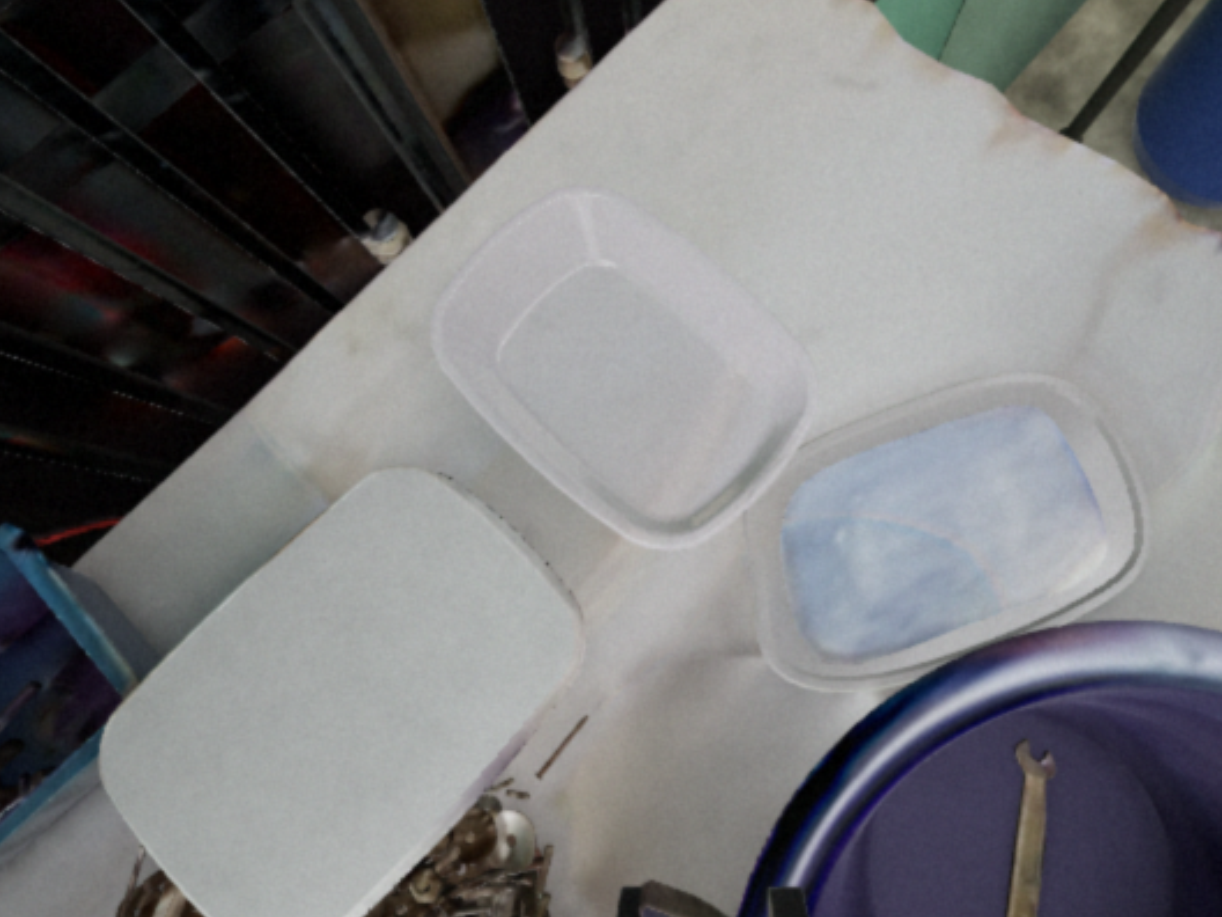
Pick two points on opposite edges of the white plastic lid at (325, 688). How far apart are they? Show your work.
Real span ≈ 15.0 cm
Edge pixels: (231, 594), (457, 820)
Span in the image = sqrt((457 - 231)^2 + (820 - 594)^2) = 320 px
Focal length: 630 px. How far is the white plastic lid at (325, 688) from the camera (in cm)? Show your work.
Distance = focal length * real span / span in the image = 630 * 15.0 / 320 = 29.5 cm
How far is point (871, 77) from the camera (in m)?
0.44
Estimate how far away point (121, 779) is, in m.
0.28
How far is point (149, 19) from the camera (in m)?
0.26
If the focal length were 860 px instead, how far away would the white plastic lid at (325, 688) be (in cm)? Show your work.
Distance = focal length * real span / span in the image = 860 * 15.0 / 320 = 40.3 cm
